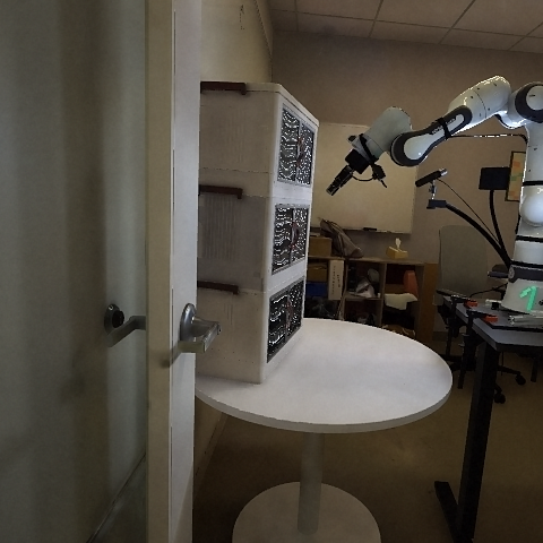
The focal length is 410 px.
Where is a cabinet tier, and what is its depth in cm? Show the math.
Location: (265, 119)
Edges: (251, 195), (260, 91)
Span in the image = sqrt((260 - 251)**2 + (195 - 91)**2) = 104 px
True span ~ 26.5 cm
Distance = focal length * true span / span in the image = 410 * 26.5 / 104 = 104.5 cm
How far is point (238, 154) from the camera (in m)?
1.095
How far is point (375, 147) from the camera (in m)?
1.281
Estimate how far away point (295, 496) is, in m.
1.741
